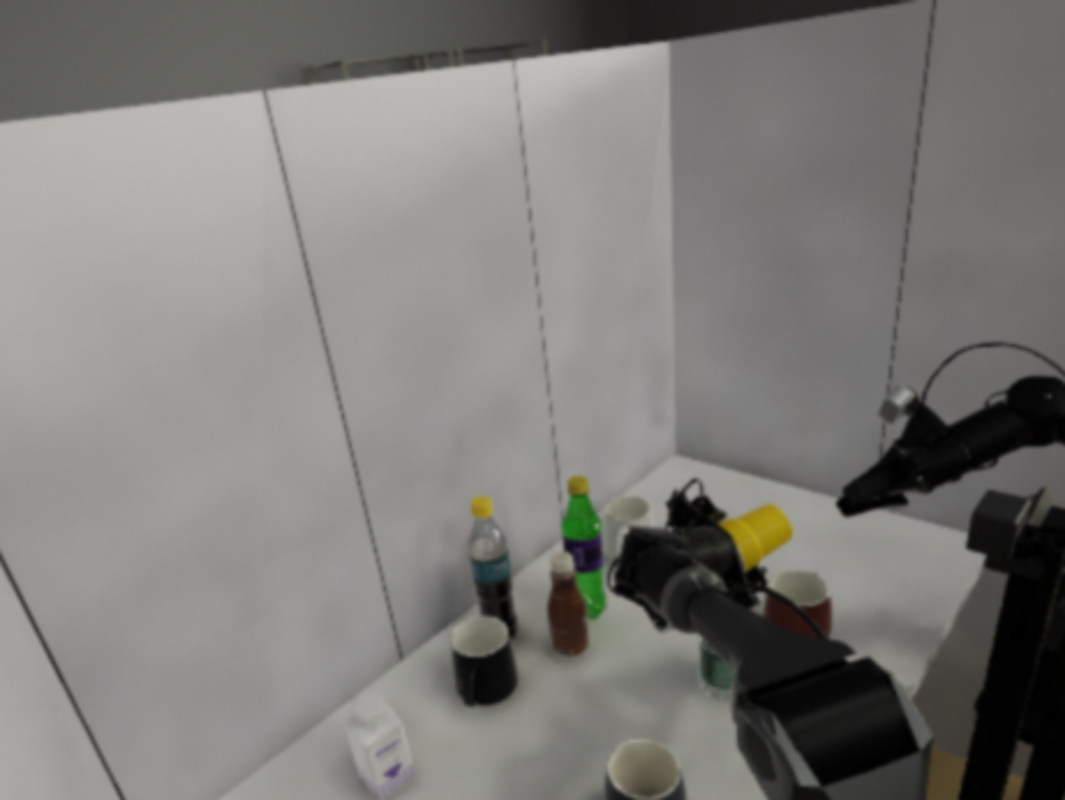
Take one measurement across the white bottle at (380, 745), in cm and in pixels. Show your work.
Physical size ≈ 6.6 cm
Edge pixels: (353, 753), (406, 738)
Apparent size = √((406 - 353)² + (753 - 738)²) = 55 px
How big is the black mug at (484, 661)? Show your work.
Physical size ≈ 12.1 cm
Edge pixels: (479, 617), (489, 704)
Apparent size = √((489 - 479)² + (704 - 617)²) = 88 px
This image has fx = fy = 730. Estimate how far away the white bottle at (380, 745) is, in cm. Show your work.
Depth = focal length · physical size / apparent size = 730 · 6.6 / 55 = 87.6 cm
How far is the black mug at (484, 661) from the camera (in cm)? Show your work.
Depth = focal length · physical size / apparent size = 730 · 12.1 / 88 = 100.4 cm
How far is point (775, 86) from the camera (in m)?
1.19
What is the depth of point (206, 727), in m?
0.92
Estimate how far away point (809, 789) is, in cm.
42.1
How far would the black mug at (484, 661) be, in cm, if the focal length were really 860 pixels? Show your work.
Depth = focal length · physical size / apparent size = 860 · 12.1 / 88 = 118.2 cm
